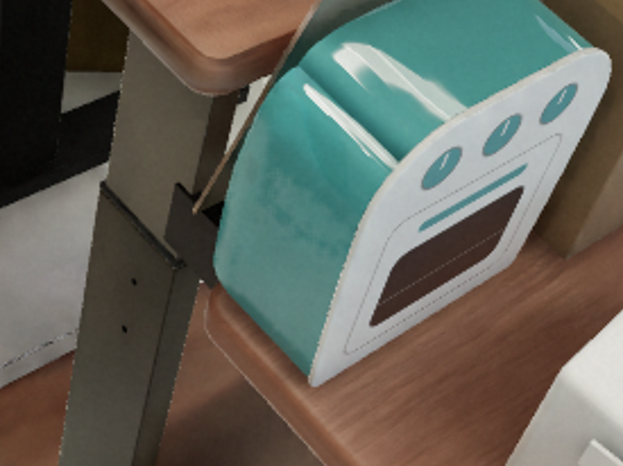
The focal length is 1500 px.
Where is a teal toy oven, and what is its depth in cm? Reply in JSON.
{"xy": [422, 84], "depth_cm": 67.4}
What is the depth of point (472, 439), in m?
0.783
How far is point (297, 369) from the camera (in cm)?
78.8
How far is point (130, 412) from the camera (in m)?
1.028
